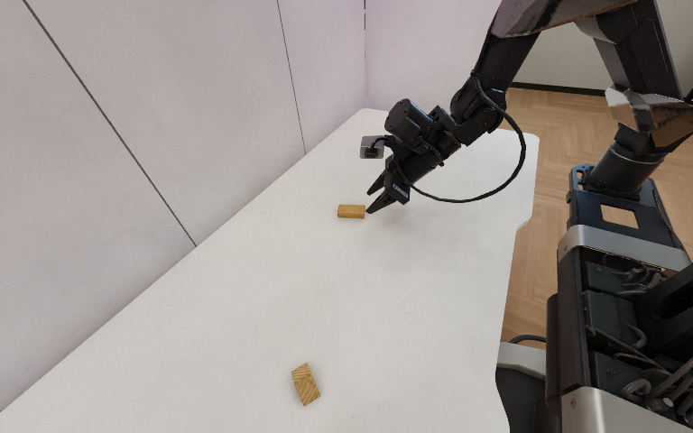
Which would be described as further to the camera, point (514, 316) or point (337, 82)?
point (514, 316)

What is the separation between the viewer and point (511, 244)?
1.688 feet

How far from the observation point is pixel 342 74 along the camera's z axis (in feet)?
2.772

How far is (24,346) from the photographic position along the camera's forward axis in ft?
1.237

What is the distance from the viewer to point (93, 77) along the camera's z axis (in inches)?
13.78

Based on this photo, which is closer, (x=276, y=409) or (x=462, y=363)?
(x=276, y=409)

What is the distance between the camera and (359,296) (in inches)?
17.95

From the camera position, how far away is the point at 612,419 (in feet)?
0.927

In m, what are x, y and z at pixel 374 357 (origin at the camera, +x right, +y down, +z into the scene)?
(0.040, 0.203, 0.385)

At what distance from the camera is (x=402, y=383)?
0.359m

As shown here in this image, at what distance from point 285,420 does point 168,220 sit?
39.2cm

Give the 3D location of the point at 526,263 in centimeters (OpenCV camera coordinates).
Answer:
(91.6, 24.1, 136.0)

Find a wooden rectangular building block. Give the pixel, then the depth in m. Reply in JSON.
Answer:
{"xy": [350, 208], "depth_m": 0.594}

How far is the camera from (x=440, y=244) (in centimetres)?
52.7

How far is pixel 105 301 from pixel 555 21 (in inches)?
30.19

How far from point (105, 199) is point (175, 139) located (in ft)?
0.465

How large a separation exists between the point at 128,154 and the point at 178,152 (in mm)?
76

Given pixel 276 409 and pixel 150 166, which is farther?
pixel 150 166
